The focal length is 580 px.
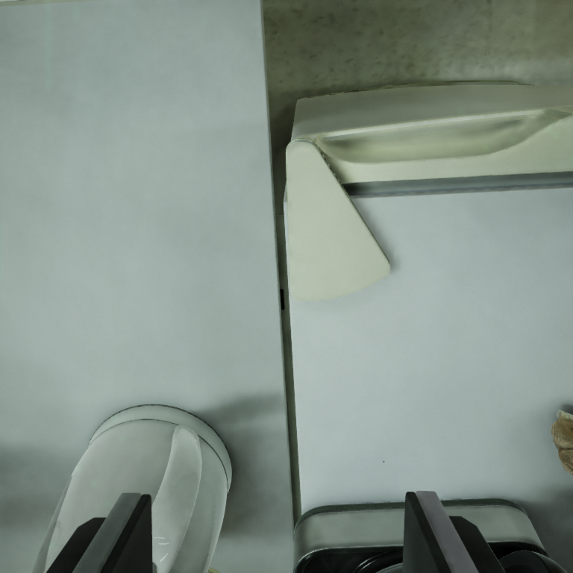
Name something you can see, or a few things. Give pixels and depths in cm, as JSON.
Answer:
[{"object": "white cabinet", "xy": [465, 156], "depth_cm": 40.1}]

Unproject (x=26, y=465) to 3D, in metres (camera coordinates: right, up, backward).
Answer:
(-0.290, -0.199, -0.650)

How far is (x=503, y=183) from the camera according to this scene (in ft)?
1.35

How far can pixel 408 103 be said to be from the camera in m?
0.62

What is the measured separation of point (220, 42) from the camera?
49.9 centimetres

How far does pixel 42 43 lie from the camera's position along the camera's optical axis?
503 millimetres

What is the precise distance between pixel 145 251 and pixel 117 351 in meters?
0.11

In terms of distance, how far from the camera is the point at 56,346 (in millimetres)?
600

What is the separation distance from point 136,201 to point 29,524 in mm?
413

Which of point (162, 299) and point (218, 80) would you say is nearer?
point (218, 80)

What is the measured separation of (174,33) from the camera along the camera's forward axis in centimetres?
49.8

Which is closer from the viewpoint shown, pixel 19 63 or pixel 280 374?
pixel 19 63

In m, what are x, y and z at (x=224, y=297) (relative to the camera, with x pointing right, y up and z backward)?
(-0.061, -0.011, -0.577)

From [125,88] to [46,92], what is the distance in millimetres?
71

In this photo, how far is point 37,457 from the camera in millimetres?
647

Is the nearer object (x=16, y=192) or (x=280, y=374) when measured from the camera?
(x=16, y=192)

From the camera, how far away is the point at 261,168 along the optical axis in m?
0.53

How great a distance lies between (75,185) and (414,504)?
1.626ft
